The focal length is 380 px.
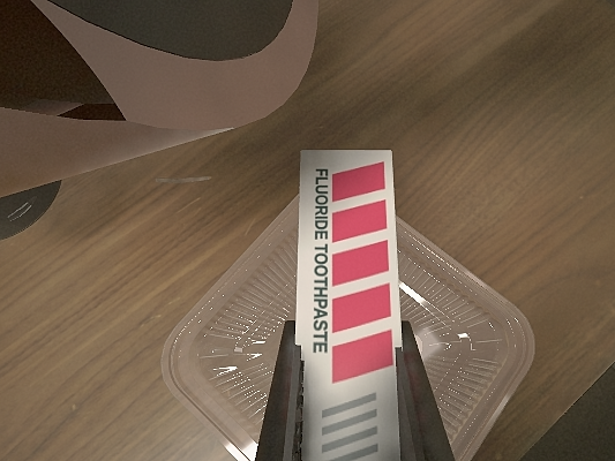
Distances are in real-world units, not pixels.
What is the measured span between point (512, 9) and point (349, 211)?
299 millimetres

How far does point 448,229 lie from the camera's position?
257 millimetres

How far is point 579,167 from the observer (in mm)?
265

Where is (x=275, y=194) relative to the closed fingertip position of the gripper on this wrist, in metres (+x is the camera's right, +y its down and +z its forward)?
(-0.036, -0.067, 0.141)

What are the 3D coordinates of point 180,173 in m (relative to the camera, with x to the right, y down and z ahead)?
(-0.091, -0.041, 0.282)

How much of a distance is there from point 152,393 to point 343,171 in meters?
0.192

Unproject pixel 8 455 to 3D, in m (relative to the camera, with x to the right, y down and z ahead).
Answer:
(-0.175, 0.132, 0.234)

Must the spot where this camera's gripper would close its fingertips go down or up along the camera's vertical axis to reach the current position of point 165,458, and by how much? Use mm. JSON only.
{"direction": "down", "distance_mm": 92}

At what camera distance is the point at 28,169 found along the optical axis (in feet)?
0.073

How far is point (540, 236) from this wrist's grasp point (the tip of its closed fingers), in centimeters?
19.3

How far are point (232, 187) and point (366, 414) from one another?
19.9 centimetres

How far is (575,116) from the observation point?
0.908 feet

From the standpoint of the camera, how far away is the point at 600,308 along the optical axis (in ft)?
0.773

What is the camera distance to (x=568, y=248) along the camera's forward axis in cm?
24.8

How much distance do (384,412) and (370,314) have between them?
0.093ft

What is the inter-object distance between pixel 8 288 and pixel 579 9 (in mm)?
483

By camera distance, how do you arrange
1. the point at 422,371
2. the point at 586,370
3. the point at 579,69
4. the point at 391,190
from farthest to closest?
the point at 579,69, the point at 586,370, the point at 391,190, the point at 422,371

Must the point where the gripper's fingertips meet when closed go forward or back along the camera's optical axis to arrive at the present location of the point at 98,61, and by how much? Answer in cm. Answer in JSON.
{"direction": "back", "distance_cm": 11.6}

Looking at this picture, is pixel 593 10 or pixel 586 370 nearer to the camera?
pixel 586 370

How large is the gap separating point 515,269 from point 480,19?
211 mm

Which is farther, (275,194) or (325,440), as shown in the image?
(275,194)

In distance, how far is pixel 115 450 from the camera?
231mm

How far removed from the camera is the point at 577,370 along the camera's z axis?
226 mm

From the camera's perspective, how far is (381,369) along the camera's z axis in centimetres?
11.4

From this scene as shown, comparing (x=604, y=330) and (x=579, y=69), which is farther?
(x=579, y=69)

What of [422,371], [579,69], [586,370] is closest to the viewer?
[422,371]

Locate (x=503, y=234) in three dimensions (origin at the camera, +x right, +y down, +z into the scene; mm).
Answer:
(135, 3, 254)
